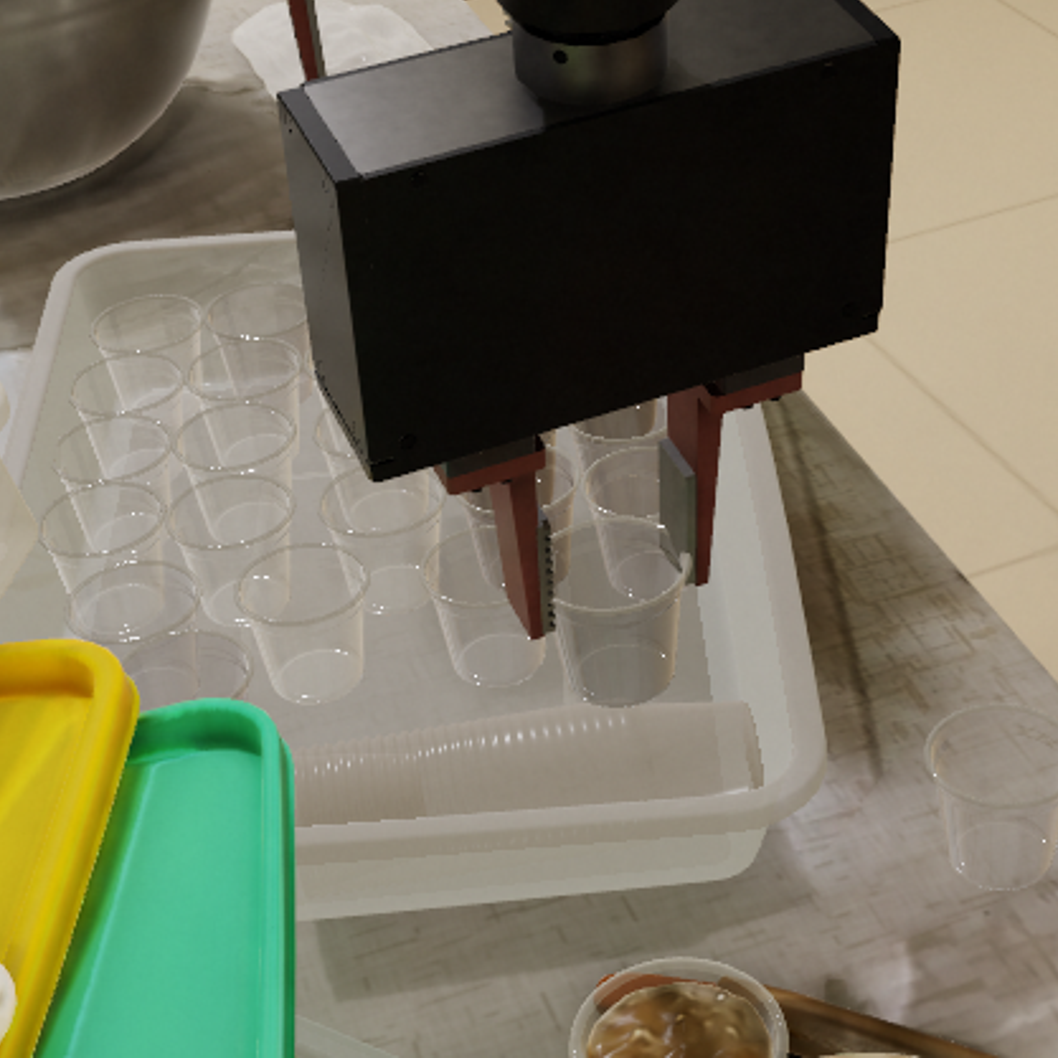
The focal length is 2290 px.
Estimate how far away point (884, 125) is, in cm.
54.9
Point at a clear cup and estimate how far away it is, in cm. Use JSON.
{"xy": [150, 318], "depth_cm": 91.9}
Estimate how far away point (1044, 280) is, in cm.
255.3
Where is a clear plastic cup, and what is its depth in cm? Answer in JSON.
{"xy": [617, 640], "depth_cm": 62.3}
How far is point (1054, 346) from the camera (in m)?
2.435
